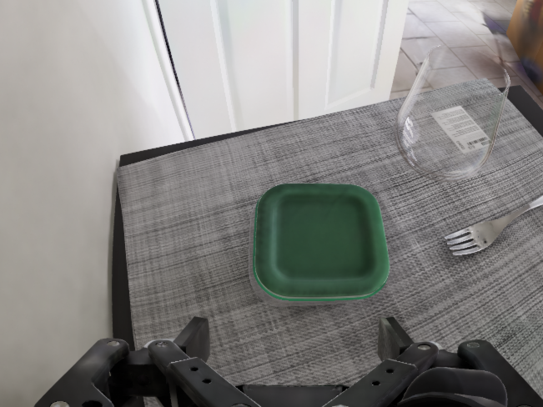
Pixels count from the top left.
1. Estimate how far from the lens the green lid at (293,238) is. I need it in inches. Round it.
Along the camera's viewing axis, the green lid at (293,238) is 9 inches out.
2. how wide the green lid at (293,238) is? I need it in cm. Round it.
In reality, the green lid at (293,238) is 9 centimetres wide.
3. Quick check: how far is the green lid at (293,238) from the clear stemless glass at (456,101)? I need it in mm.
The distance from the green lid at (293,238) to the clear stemless glass at (456,101) is 146 millimetres.
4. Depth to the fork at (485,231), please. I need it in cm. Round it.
In camera coordinates, the fork at (485,231) has a depth of 26 centimetres.
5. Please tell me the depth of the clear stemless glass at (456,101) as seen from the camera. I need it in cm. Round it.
From the lens, the clear stemless glass at (456,101) is about 22 centimetres away.
